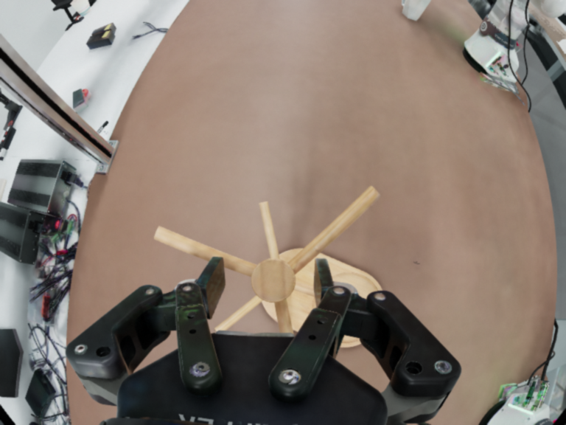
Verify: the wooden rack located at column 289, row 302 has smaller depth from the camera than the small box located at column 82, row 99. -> yes
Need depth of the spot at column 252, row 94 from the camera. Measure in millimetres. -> around 520 millimetres
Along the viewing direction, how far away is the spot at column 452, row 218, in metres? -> around 0.447 metres
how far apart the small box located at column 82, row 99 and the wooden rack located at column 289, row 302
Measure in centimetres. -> around 74.4 centimetres
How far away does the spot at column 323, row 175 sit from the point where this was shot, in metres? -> around 0.469 metres
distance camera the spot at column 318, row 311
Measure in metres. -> around 0.092 metres
